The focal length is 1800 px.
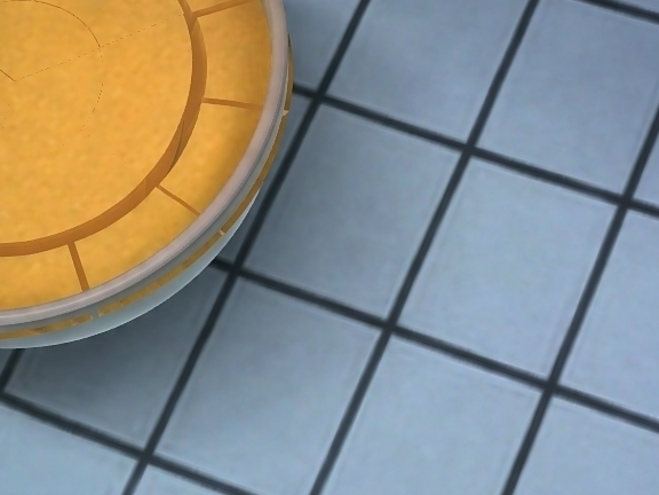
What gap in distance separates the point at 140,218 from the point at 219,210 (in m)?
0.018

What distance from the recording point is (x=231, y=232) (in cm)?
37.0

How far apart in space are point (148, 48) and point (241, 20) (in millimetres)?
21

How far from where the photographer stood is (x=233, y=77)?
1.224ft

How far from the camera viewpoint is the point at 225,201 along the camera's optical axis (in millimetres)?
354

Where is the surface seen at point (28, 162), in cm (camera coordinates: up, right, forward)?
(1.8, -6.2, 37.0)

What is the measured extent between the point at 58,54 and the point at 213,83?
34mm

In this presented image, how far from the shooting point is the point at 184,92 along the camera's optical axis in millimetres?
370

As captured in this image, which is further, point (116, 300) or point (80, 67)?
point (80, 67)

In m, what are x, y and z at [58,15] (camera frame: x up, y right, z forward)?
(0.049, -0.057, 0.383)

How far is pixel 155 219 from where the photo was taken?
1.183 feet

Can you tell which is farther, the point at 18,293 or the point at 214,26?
the point at 214,26

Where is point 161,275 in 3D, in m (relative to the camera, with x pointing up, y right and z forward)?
(-0.005, -0.033, 0.353)

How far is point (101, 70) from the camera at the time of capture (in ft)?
1.233

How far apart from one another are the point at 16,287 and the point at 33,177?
0.083 feet

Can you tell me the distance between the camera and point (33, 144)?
14.64 inches

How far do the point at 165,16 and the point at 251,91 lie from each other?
0.026 m

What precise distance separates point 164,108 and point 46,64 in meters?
0.029

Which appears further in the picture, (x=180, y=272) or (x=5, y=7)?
(x=5, y=7)

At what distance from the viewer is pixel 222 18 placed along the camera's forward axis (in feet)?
1.247

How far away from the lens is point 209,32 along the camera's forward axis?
0.378m
